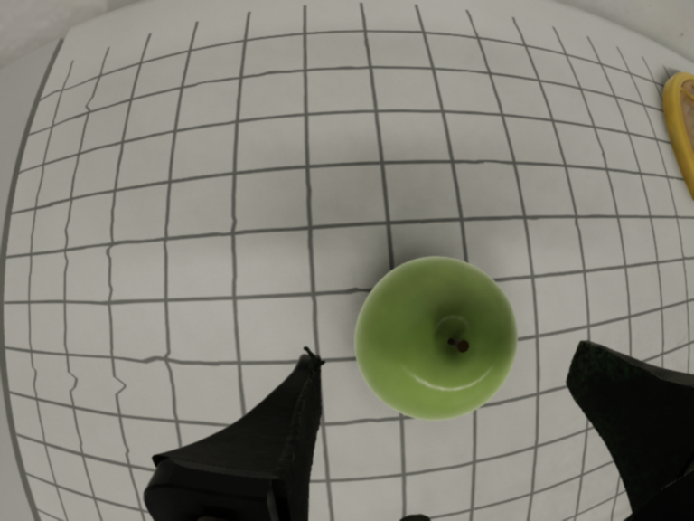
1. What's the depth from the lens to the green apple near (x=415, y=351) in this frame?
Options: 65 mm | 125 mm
125 mm
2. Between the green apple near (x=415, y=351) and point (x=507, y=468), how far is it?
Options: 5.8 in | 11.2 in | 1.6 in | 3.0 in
5.8 in
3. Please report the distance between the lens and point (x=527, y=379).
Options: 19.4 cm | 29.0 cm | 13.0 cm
19.4 cm
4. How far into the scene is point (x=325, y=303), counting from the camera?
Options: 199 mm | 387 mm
199 mm
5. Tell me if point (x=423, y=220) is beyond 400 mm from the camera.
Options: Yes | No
No
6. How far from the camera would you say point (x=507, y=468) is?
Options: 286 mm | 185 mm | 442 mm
185 mm
